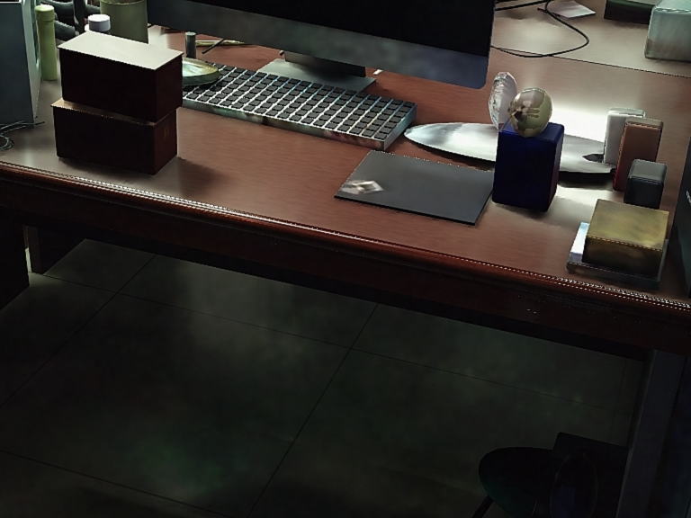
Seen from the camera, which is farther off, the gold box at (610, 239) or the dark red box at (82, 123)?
It's the dark red box.
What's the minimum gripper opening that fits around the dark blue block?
9 centimeters wide.
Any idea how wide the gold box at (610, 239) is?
9 centimeters
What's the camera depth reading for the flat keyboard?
Somewhere near 171 centimeters.
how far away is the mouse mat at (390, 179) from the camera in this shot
Close to 152 centimeters.
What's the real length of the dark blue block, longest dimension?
Around 16 centimeters, longest side.
